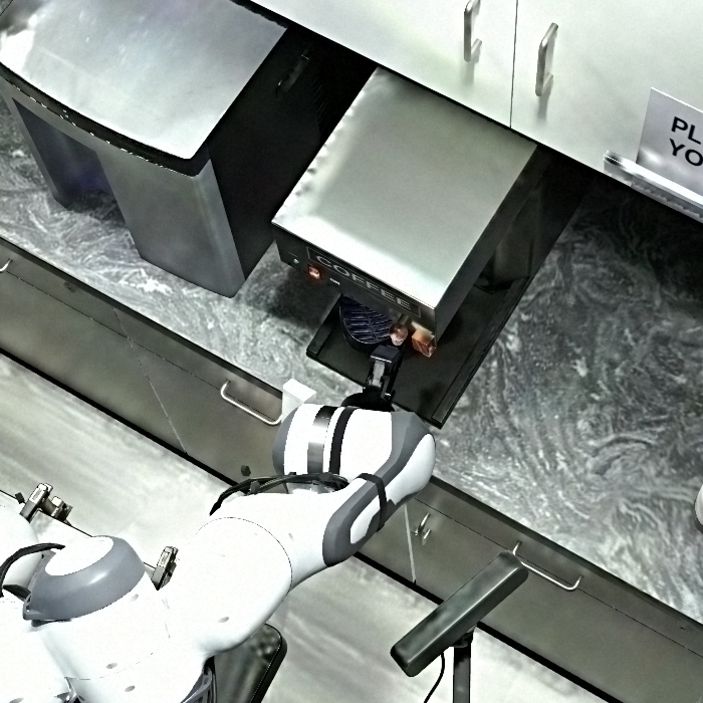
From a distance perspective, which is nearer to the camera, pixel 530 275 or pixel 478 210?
pixel 478 210

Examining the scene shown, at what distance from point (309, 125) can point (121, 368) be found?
690 millimetres

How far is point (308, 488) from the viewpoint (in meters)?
1.85

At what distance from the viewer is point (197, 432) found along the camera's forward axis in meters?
2.83

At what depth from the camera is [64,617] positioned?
4.989 ft

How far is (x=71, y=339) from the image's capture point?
107.43 inches

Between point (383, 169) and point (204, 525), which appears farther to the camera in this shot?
point (383, 169)

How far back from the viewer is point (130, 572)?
153.6 centimetres

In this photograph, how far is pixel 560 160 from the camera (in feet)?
6.60

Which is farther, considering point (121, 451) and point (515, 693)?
point (121, 451)

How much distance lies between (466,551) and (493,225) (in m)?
0.79

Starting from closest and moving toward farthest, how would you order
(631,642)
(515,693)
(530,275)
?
1. (530,275)
2. (631,642)
3. (515,693)

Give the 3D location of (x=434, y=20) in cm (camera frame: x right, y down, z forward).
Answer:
(8.8, -35.2, 172.8)

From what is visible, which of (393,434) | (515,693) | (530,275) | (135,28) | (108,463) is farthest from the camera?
(108,463)

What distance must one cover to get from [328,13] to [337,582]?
1.38 metres

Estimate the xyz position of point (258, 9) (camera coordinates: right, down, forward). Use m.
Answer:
(-0.113, -0.415, 1.972)

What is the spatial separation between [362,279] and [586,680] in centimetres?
127.8

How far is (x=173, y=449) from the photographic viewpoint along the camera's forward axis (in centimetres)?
305.8

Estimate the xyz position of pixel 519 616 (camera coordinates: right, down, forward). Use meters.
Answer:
(0.277, 0.435, 2.694)

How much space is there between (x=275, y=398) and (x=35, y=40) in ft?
2.05

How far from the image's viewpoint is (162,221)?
212.1 cm

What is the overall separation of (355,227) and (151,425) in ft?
4.12

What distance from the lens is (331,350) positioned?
7.333 feet
